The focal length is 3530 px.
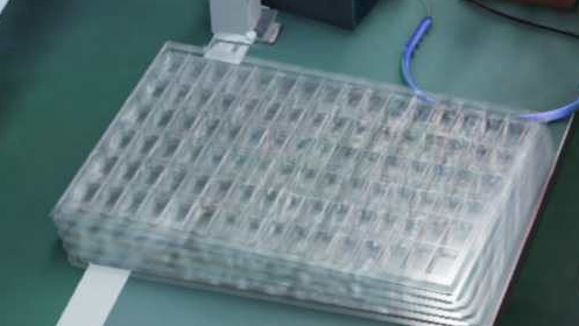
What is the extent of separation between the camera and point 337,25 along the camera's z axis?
366.1 cm

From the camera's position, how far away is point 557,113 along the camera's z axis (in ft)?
11.557

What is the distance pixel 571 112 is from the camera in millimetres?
3527

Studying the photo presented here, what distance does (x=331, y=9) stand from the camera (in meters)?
3.653

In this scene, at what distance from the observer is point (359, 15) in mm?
3659
